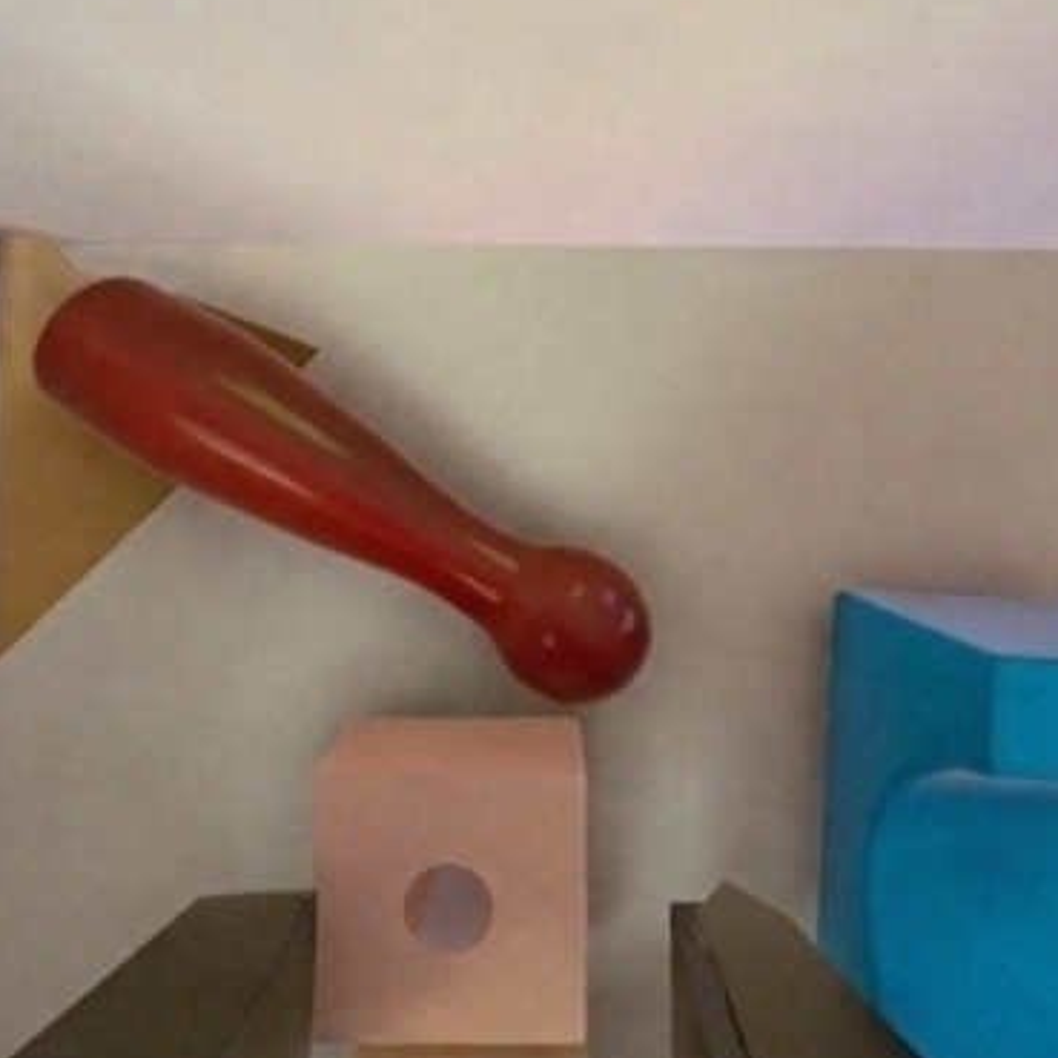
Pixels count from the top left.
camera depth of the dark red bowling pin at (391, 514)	6 cm
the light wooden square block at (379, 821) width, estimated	3 cm
